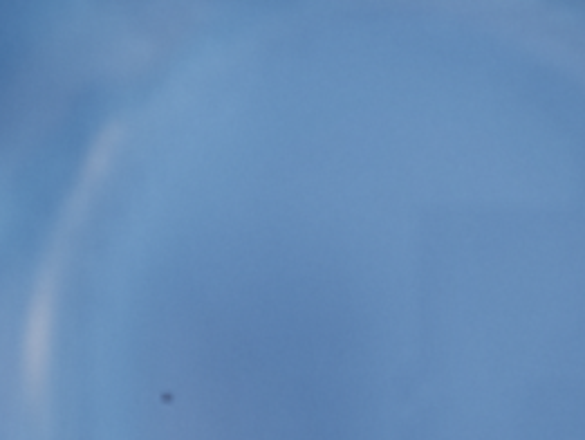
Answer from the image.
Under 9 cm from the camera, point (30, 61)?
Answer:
no
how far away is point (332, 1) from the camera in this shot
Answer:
20.0 cm
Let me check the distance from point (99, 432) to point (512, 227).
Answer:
6.3 cm
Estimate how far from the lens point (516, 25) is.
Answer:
18.8 cm
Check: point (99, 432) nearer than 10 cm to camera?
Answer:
no
